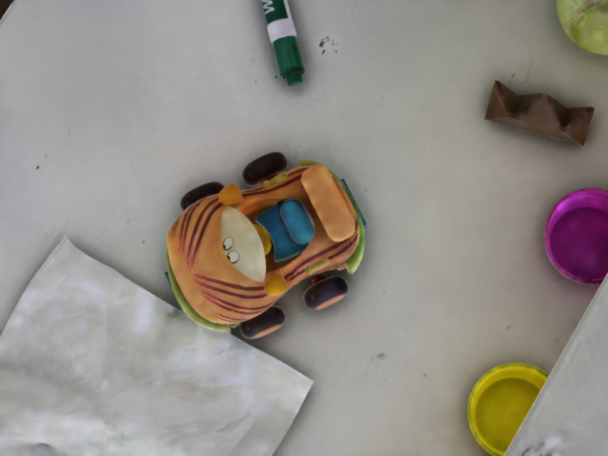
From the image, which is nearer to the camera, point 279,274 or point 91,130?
point 279,274

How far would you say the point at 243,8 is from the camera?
111.2 cm

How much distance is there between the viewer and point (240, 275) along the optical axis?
1.022 metres

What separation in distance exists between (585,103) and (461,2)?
0.334 feet

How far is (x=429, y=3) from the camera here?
1.110m

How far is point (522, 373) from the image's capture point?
1050 millimetres

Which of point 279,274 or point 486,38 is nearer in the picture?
point 279,274

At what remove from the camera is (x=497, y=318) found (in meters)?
1.073

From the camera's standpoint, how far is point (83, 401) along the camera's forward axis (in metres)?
1.055

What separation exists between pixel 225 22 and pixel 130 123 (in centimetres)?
8.9

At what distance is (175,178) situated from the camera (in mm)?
1093

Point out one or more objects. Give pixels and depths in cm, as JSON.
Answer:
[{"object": "brown folded strip", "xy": [543, 121], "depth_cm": 107.2}, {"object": "orange tiger toy car", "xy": [314, 217], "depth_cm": 103.6}, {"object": "green marker", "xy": [285, 27], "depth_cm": 109.2}]

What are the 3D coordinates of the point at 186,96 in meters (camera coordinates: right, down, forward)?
(-0.074, -0.083, 1.103)

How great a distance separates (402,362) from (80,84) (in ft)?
0.883

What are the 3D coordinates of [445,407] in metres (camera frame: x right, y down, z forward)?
(0.086, 0.109, 1.064)

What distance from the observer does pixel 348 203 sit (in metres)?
1.043

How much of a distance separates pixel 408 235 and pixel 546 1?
0.175 meters
